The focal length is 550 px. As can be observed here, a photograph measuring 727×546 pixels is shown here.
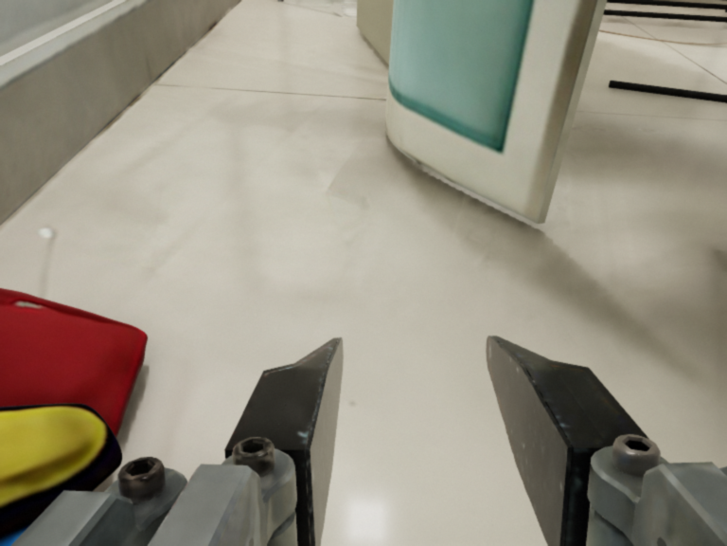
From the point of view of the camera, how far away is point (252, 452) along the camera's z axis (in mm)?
71

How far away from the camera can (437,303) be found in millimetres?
390

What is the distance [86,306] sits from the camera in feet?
1.213

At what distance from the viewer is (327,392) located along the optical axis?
3.89 inches

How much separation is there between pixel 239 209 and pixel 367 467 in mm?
274

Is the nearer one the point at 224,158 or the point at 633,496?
the point at 633,496

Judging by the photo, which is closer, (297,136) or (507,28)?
(507,28)

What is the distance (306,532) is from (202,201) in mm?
442

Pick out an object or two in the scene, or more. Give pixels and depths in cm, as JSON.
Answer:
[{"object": "black rod", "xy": [698, 95], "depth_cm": 78.1}]

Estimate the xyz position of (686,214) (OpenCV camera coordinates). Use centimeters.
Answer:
(29.9, -5.4, 51.2)

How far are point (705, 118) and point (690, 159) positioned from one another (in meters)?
0.156

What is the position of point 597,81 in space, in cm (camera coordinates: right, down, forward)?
(35.3, -28.9, 83.3)

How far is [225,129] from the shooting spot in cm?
61.9

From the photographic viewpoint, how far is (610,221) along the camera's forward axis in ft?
1.624

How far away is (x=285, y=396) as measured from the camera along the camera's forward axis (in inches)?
3.60

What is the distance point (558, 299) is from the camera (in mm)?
401

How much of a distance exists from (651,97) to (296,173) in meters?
0.554

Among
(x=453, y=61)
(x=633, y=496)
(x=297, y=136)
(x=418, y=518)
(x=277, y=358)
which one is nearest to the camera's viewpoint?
(x=633, y=496)
